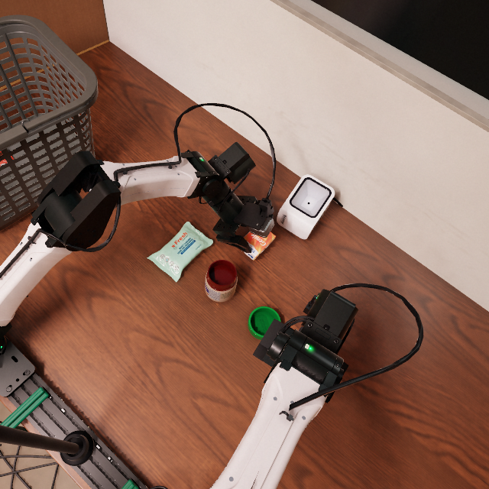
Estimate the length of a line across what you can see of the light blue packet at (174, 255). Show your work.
Physical size: about 12.4 cm
Edges: (162, 270), (198, 230)
Size in pixels = sqrt((198 - 162)^2 + (270 - 230)^2) = 54 px
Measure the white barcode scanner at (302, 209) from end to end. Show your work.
Physical size: about 13.6 cm
Edges: (289, 230), (321, 181)
Size in pixels = sqrt((321 - 289)^2 + (230 - 181)^2) = 59 px
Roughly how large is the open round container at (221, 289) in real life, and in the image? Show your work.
Physical size: about 9.3 cm
Edges: (221, 259), (221, 301)
Size in pixels = 301 - 259 = 42 px
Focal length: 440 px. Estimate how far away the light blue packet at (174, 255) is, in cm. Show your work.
Depth = focal length * physical size / size in pixels = 440 * 12.4 / 54 = 101.0 cm
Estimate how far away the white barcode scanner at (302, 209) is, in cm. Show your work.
Depth = focal length * physical size / size in pixels = 440 * 13.6 / 59 = 101.4 cm
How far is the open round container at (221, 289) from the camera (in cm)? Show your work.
Depth = focal length * physical size / size in pixels = 440 * 9.3 / 42 = 97.4 cm
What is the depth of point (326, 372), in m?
0.489
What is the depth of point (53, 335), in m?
0.874
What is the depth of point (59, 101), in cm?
102.3
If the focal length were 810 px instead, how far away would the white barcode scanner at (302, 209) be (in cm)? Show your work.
Depth = focal length * physical size / size in pixels = 810 * 13.6 / 59 = 186.7 cm
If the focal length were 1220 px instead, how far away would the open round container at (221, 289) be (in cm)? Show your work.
Depth = focal length * physical size / size in pixels = 1220 * 9.3 / 42 = 270.1 cm
